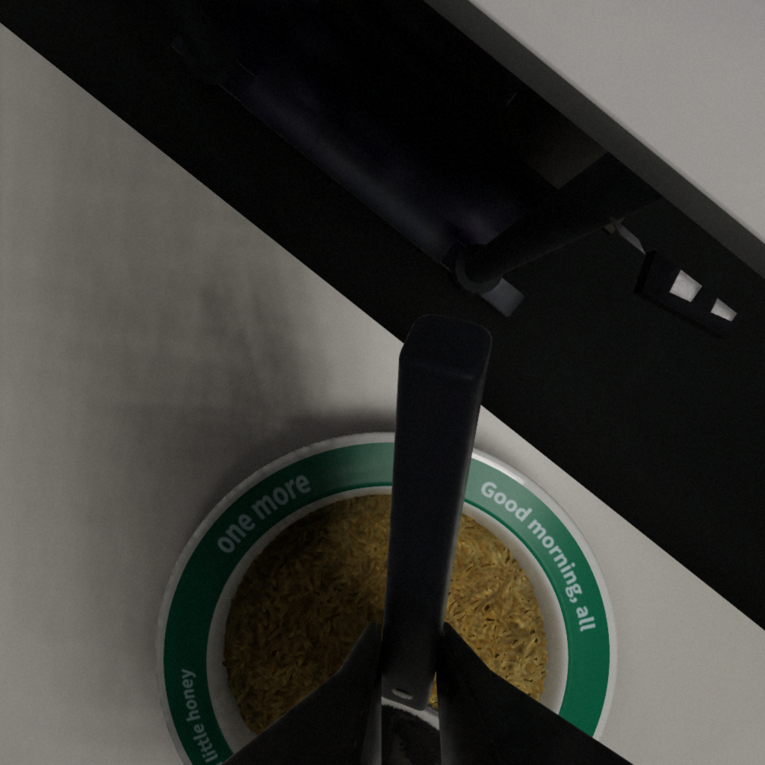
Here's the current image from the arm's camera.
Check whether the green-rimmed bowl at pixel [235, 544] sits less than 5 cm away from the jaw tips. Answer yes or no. No
